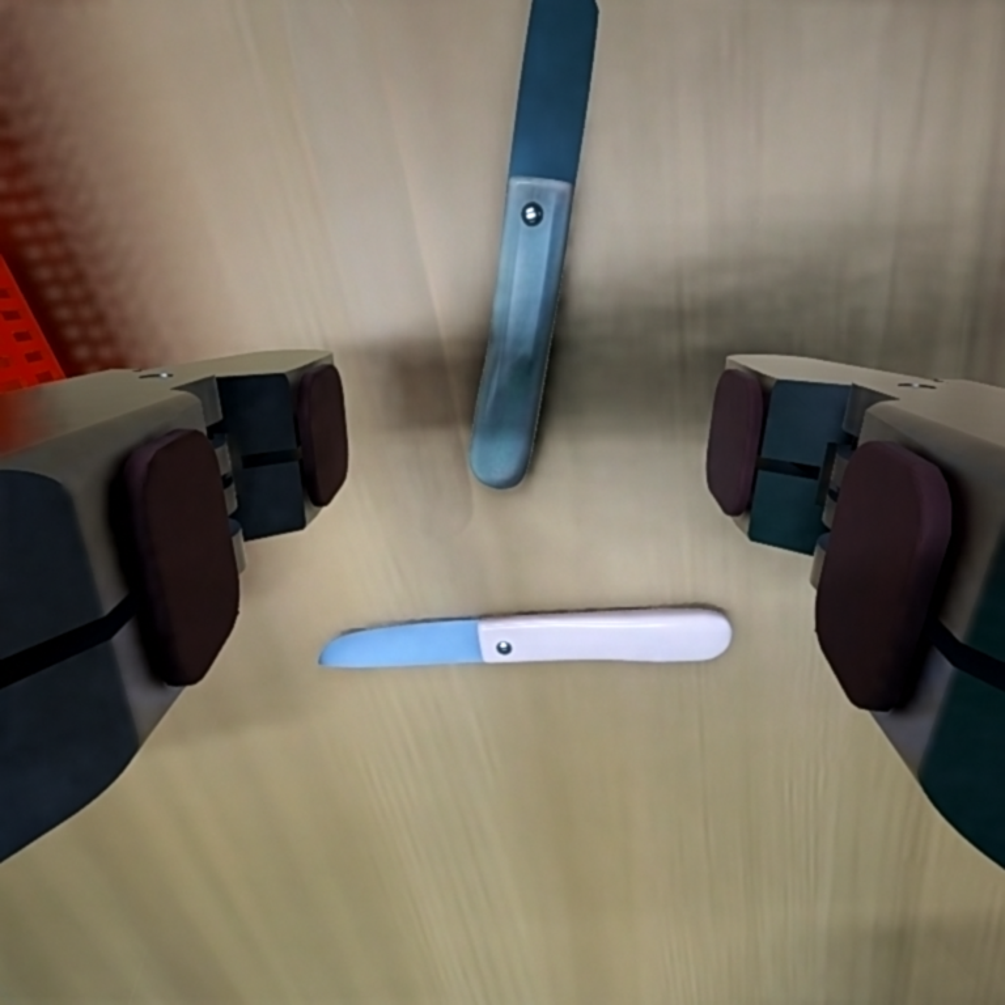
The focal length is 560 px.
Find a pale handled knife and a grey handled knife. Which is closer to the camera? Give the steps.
Pale handled knife: at (380, 648), depth: about 24.1 cm
Grey handled knife: at (556, 25), depth: about 16.0 cm
Compare the depths: 16.0 < 24.1
Closer: grey handled knife
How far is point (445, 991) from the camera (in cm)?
34.0
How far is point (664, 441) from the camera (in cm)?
20.4
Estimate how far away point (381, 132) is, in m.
0.174
